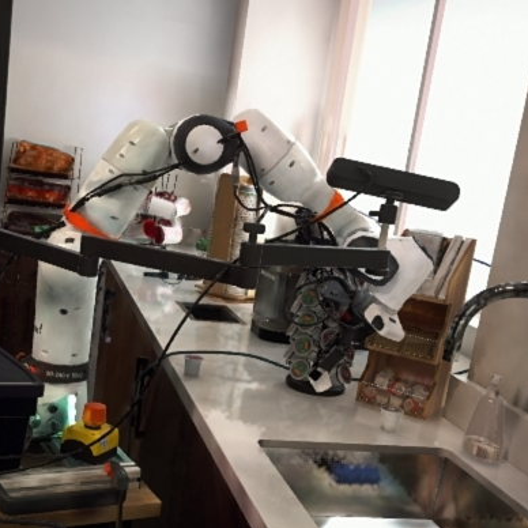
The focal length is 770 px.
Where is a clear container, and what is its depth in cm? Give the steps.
Position in the image: (489, 426)
Opposite edges: (479, 459), (494, 397)
Apparent size = √((494 − 479)² + (459 − 397)²) = 64 px
Physical size ≈ 12.8 cm
Distance = focal length × physical size ÷ apparent size = 770 × 12.8 ÷ 64 = 154.0 cm
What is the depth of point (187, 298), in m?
2.822
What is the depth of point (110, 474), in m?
1.323
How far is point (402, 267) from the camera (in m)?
1.500
